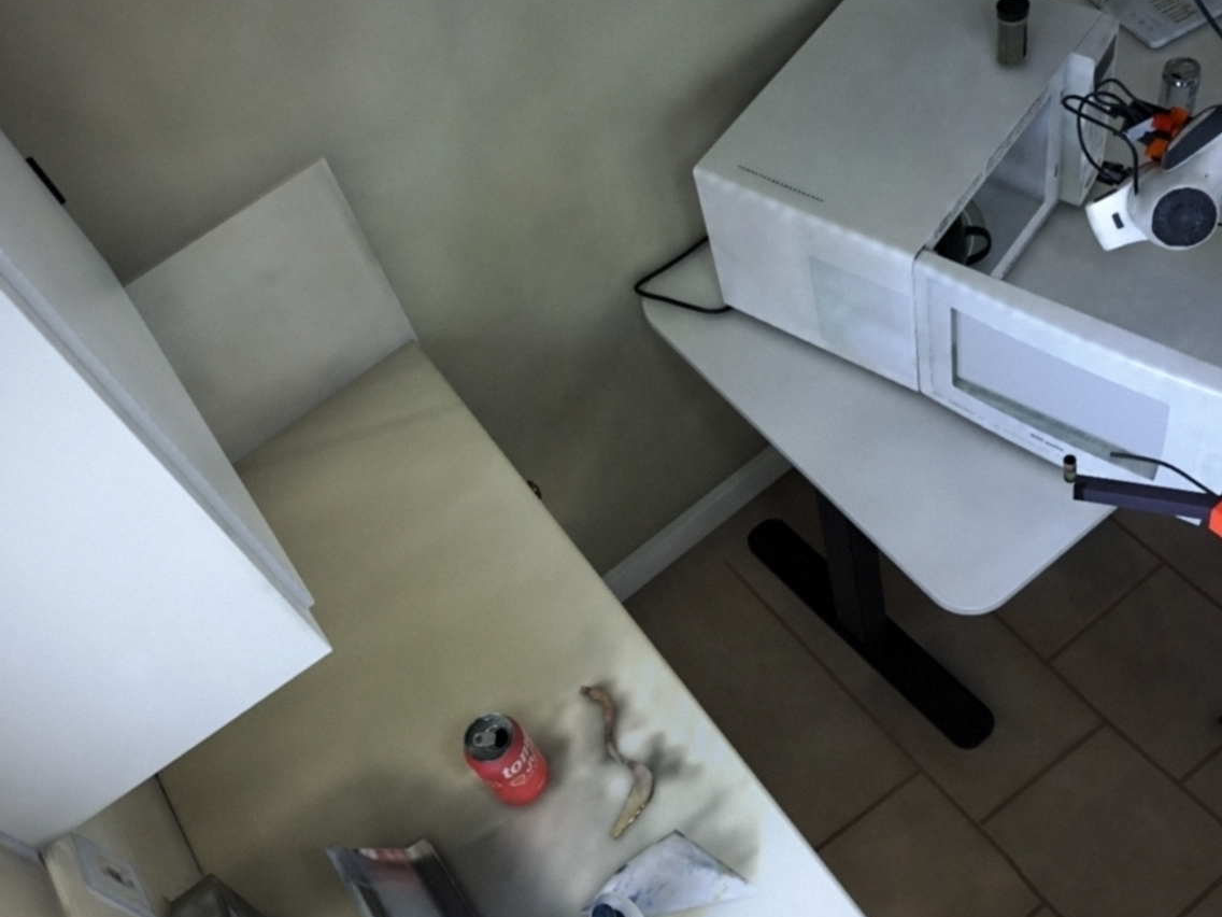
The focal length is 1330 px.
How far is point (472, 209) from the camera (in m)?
1.844
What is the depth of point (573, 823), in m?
1.457
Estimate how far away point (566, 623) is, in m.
1.599
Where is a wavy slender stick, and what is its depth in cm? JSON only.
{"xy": [645, 777], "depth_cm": 146.7}
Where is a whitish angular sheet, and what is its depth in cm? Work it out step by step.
Pixel: (681, 860)
Edges: (658, 841), (673, 911)
Size in pixels = √((673 - 658)² + (911 - 841)²) = 72 px
Actual size ≈ 7.2 cm
Depth = focal length × actual size / size in pixels = 1330 × 7.2 / 72 = 133.0 cm
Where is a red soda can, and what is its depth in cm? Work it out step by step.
Pixel: (517, 759)
Edges: (482, 779), (529, 738)
Size in pixels = √((529 - 482)² + (779 - 738)²) = 62 px
Actual size ≈ 6.4 cm
Depth = focal length × actual size / size in pixels = 1330 × 6.4 / 62 = 137.3 cm
